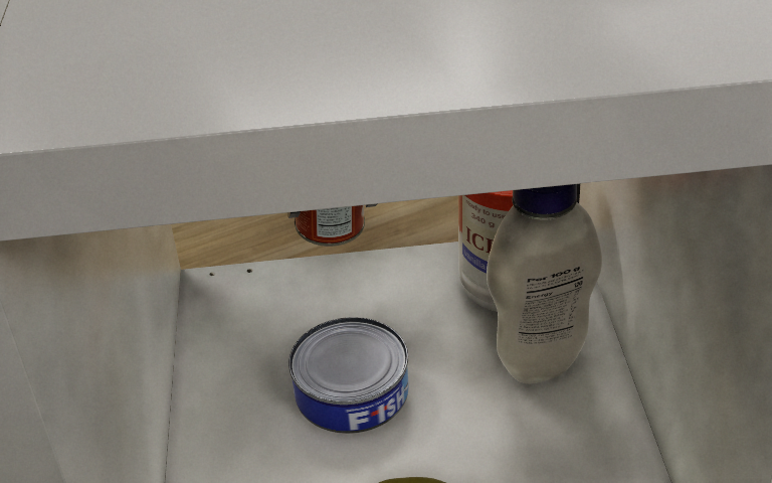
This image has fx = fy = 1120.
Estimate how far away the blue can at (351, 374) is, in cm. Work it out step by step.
True size ≈ 8.2 cm
Endpoints: (291, 377), (408, 373)
Size in the image = √((408 − 291)² + (377 − 373)²) = 117 px
Distance from the camera = focal length × true size / size in the image = 1120 × 8.2 / 117 = 78.5 cm
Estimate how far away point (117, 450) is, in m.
0.623
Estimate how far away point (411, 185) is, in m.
0.426
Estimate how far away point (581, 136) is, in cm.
42.0
